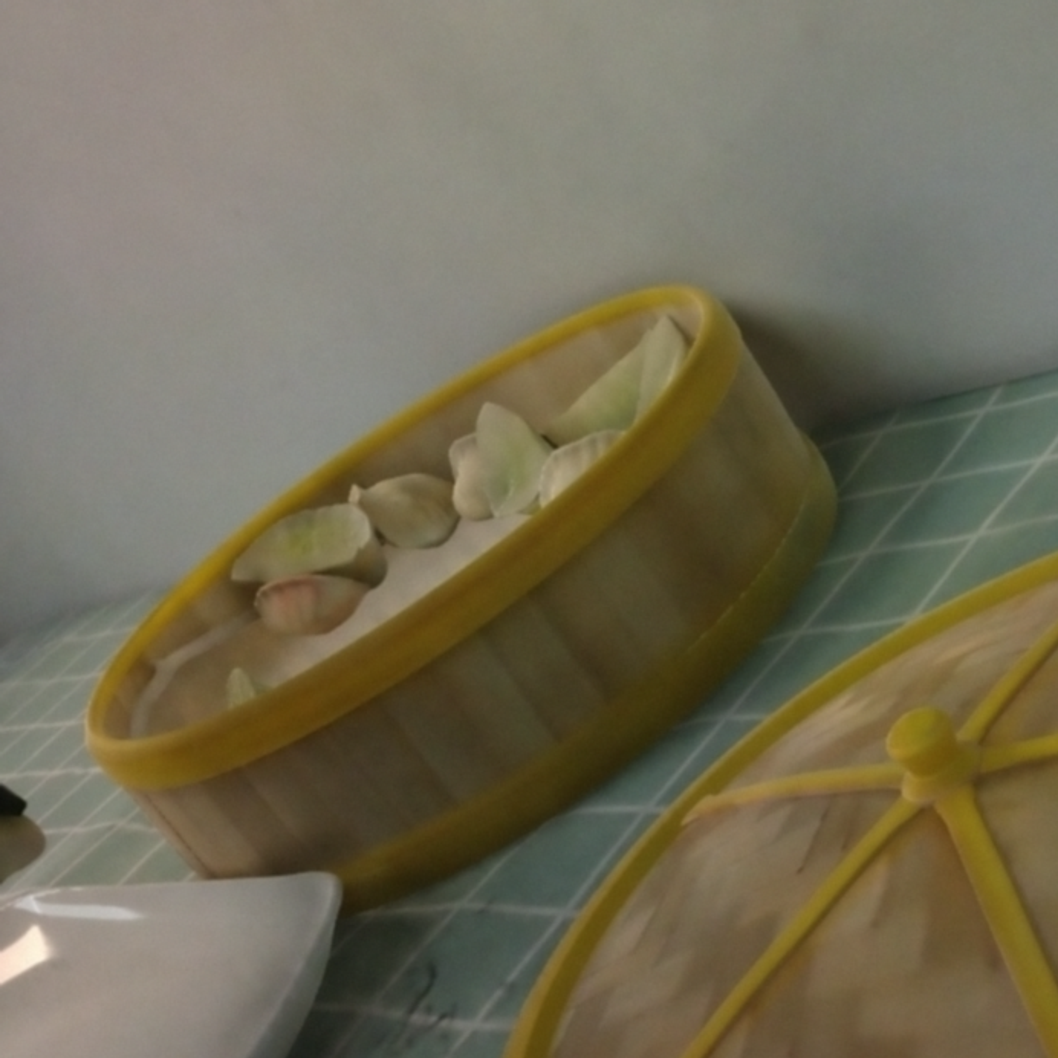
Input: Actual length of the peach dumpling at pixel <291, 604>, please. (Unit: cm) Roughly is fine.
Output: About 4 centimetres, I think.
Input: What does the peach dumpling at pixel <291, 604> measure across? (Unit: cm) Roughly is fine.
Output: Approximately 2 centimetres.
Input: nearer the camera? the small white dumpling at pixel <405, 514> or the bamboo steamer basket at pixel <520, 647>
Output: It's the bamboo steamer basket.
